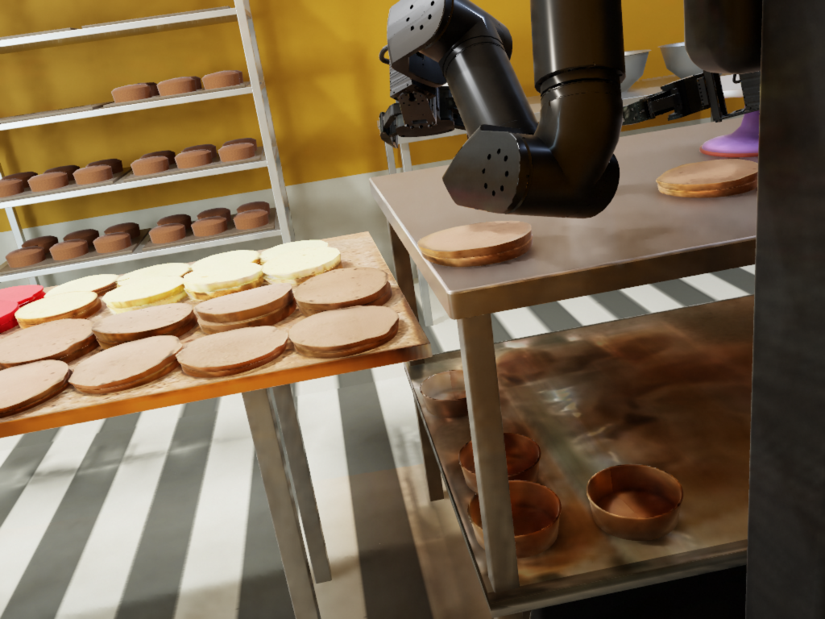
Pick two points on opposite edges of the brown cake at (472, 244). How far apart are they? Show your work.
Actual span ≈ 15.9 cm
Edge pixels: (421, 252), (532, 236)
Apparent span = √((532 − 421)² + (252 − 236)²) = 112 px
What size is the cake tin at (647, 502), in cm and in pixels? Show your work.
Actual span ≈ 14.2 cm
Edge pixels: (589, 502), (681, 502)
Apparent span = 681 − 589 = 92 px
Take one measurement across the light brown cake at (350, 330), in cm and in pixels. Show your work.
Actual span ≈ 15.4 cm
Edge pixels: (291, 341), (398, 322)
Apparent span = √((398 − 291)² + (341 − 322)²) = 109 px
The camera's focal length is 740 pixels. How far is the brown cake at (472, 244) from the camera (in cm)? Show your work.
Depth = focal length × actual span ÷ apparent span = 740 × 15.9 ÷ 112 = 105.1 cm
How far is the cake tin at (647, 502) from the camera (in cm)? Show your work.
Depth = focal length × actual span ÷ apparent span = 740 × 14.2 ÷ 92 = 114.2 cm
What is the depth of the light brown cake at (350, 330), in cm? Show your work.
Depth = focal length × actual span ÷ apparent span = 740 × 15.4 ÷ 109 = 104.6 cm
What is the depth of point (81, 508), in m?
2.260
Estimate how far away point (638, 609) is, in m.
1.256
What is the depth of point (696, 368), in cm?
168.9
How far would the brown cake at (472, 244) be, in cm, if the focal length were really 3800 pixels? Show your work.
Depth = focal length × actual span ÷ apparent span = 3800 × 15.9 ÷ 112 = 539.5 cm
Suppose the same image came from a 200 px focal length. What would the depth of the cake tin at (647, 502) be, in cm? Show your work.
Depth = focal length × actual span ÷ apparent span = 200 × 14.2 ÷ 92 = 30.9 cm
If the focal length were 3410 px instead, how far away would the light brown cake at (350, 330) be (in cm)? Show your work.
Depth = focal length × actual span ÷ apparent span = 3410 × 15.4 ÷ 109 = 481.8 cm
